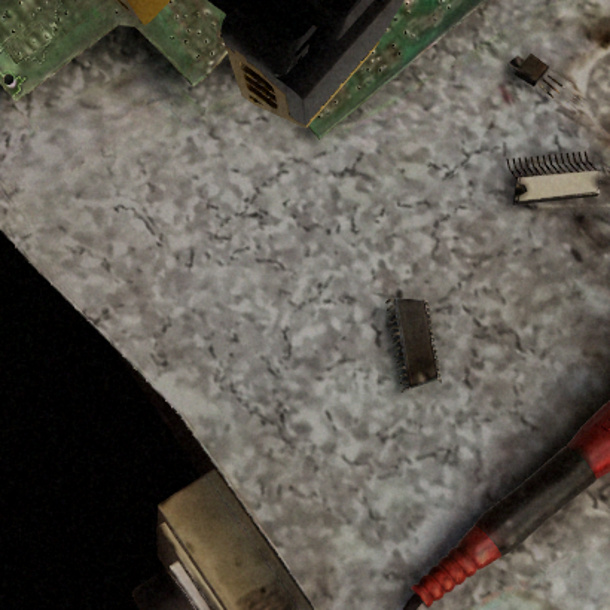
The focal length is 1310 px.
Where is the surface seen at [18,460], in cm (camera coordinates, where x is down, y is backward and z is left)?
(14.5, -120.6, 26.8)

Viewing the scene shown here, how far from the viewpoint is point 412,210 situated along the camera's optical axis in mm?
493

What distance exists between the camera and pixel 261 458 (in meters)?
0.455

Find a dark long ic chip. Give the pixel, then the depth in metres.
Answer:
(415, 354), 0.468 metres

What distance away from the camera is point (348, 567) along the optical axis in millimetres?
445

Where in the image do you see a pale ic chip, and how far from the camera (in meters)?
(552, 189), 0.498 meters

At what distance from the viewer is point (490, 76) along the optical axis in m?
0.516

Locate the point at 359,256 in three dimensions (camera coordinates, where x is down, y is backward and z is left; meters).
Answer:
(-0.017, -0.485, -0.019)

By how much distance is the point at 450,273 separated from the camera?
48.7cm

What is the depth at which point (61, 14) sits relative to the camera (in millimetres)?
483

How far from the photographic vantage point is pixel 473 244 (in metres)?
0.491

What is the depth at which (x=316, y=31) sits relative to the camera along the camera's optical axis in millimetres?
341
